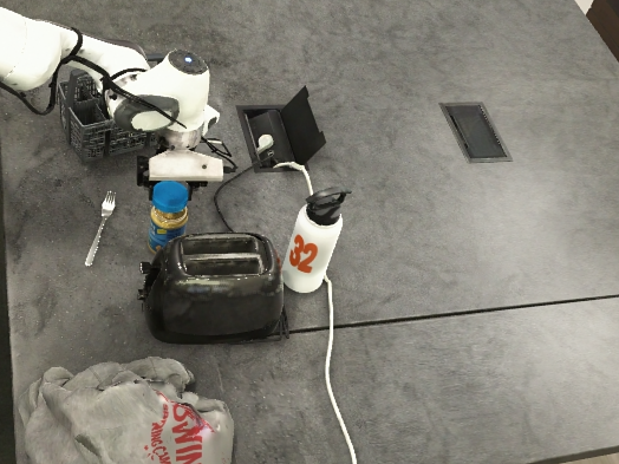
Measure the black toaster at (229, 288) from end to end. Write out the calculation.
Physical size ≈ 27.1 cm
Opposite edges: (142, 288), (283, 288)
Size in the image = 283 − 142 = 141 px
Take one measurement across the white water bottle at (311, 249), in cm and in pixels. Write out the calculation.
Physical size ≈ 8.8 cm
Opposite edges: (289, 243), (330, 256)
Size in the image = √((330 − 289)² + (256 − 243)²) = 43 px
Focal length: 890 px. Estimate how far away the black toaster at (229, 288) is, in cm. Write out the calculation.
Distance = focal length × physical size / size in the image = 890 × 27.1 / 141 = 171.1 cm
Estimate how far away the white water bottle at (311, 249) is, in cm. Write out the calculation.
Distance = focal length × physical size / size in the image = 890 × 8.8 / 43 = 182.1 cm
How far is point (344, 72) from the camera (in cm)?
242.4
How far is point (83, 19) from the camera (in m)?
2.320
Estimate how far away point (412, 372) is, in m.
1.841
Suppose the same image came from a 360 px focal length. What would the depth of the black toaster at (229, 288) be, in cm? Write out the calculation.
Distance = focal length × physical size / size in the image = 360 × 27.1 / 141 = 69.2 cm
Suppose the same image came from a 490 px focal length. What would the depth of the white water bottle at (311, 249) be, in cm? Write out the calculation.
Distance = focal length × physical size / size in the image = 490 × 8.8 / 43 = 100.3 cm
